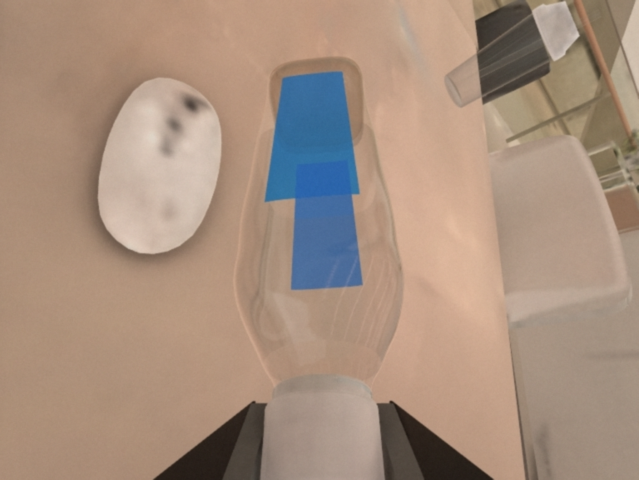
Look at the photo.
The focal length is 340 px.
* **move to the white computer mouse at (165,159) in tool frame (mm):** left 85, up 103 and forward 87
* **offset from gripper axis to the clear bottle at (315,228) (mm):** left 2 and up 67
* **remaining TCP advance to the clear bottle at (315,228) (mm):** 6
